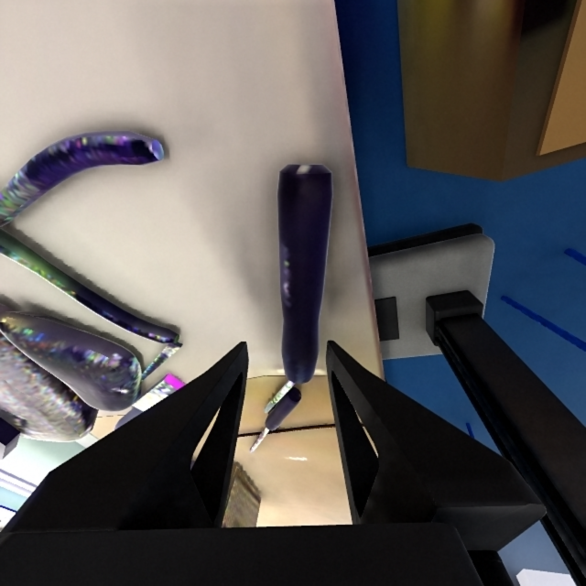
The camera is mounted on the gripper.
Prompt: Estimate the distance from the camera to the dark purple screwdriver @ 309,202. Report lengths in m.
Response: 0.077 metres

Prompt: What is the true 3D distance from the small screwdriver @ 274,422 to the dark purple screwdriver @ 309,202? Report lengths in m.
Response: 0.177 metres

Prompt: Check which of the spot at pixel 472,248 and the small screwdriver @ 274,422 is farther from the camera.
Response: The spot at pixel 472,248

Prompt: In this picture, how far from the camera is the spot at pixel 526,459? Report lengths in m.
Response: 0.369 metres

